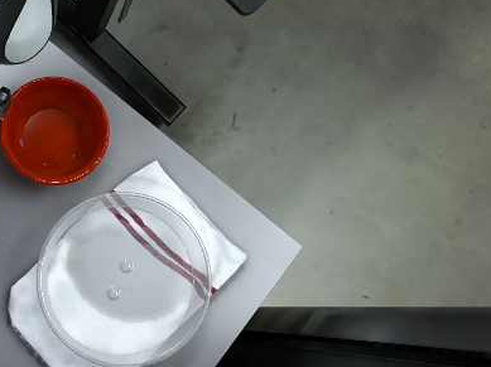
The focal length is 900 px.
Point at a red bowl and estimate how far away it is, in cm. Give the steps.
Location: (61, 136)
Edge pixels: (30, 180), (78, 83)
Size in the image = √((78 - 30)² + (180 - 83)²) = 108 px
Physical size ≈ 16.3 cm
Depth = focal length × physical size / size in the image = 900 × 16.3 / 108 = 135.8 cm
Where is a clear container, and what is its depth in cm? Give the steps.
Location: (118, 256)
Edge pixels: (36, 279), (212, 279)
Size in the image = 212 - 36 = 176 px
Physical size ≈ 25.8 cm
Depth = focal length × physical size / size in the image = 900 × 25.8 / 176 = 131.9 cm
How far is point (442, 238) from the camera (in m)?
2.444
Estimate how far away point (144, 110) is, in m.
2.369
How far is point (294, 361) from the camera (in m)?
1.311
